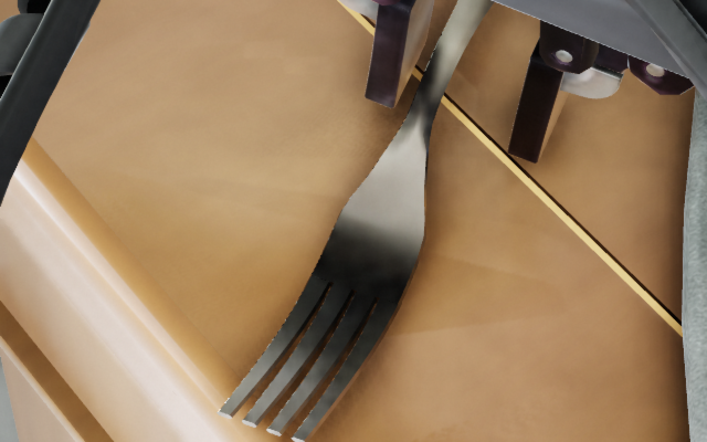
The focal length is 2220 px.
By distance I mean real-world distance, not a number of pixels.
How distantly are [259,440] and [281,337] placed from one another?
0.070 feet

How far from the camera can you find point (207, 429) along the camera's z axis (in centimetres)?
46.4

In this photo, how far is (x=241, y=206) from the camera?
0.48m

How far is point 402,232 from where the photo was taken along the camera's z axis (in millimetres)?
472

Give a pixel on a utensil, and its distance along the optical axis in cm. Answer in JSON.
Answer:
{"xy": [391, 216], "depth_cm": 47.3}

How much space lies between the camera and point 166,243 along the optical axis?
1.556 ft

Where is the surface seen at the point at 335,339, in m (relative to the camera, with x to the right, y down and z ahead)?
(-0.004, 0.024, 0.454)

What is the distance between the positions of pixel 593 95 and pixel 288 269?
0.242 feet

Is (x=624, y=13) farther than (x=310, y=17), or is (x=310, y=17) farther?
(x=310, y=17)

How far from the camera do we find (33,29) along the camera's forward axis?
11.21 inches

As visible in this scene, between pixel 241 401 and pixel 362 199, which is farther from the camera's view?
pixel 362 199

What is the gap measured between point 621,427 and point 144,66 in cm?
13.7

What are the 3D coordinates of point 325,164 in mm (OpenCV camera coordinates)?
(-6, -12, 487)

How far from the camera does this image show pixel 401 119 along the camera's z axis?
1.622ft

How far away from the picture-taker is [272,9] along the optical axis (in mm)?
513

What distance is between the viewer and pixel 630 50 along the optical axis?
0.31 meters

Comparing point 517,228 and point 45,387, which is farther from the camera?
point 45,387

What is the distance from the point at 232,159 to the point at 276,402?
0.205 ft
